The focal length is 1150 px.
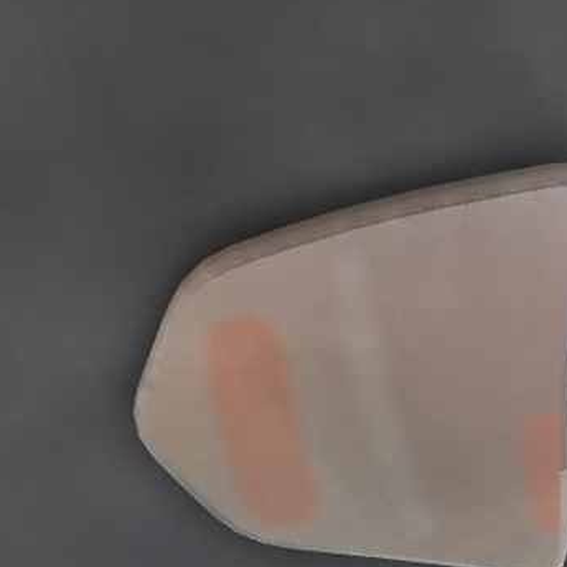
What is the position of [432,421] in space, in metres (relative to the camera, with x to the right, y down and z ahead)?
(0.019, 0.018, 0.148)

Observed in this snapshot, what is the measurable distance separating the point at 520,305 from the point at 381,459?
2.9 centimetres

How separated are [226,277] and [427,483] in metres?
0.041

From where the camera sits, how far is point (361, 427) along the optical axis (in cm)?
14.9

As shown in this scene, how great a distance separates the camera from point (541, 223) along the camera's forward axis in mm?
133

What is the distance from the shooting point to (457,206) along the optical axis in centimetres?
13.3

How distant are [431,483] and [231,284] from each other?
0.131 ft

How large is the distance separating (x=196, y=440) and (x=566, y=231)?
0.055 meters

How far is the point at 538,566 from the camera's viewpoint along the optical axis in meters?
0.160

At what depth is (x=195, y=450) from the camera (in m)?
0.153

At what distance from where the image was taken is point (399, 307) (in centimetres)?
14.0

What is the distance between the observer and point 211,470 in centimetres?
15.4

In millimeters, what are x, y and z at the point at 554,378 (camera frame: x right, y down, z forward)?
(34, 12, 144)

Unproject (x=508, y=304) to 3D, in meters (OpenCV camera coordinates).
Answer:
(0.027, 0.002, 0.139)

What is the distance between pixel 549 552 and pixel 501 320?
40 millimetres

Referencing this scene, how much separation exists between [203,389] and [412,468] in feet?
0.099

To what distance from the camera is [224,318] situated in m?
0.142

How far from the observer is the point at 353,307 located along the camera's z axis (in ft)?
0.460

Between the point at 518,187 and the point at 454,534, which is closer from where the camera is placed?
the point at 518,187
